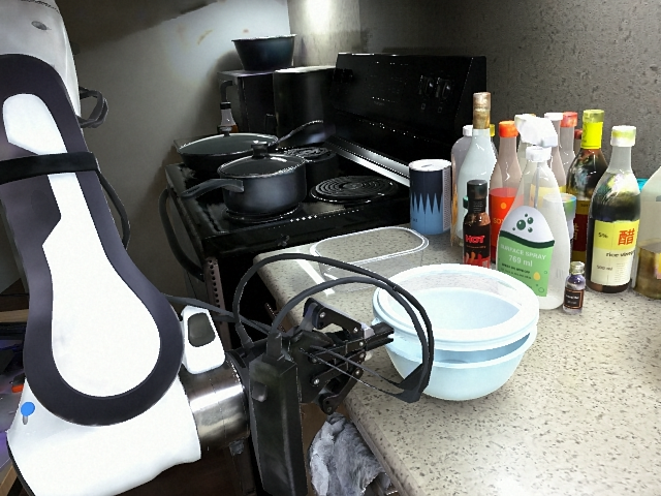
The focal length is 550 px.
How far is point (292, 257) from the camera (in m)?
0.46
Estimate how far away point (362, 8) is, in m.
1.80
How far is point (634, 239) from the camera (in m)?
0.82
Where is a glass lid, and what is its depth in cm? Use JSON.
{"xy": [251, 168], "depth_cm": 115.3}
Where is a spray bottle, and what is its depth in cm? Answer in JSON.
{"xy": [538, 255], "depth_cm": 79.2}
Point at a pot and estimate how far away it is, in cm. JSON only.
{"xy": [266, 186], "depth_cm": 114.3}
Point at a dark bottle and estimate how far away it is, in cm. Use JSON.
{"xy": [602, 261], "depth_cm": 83.5}
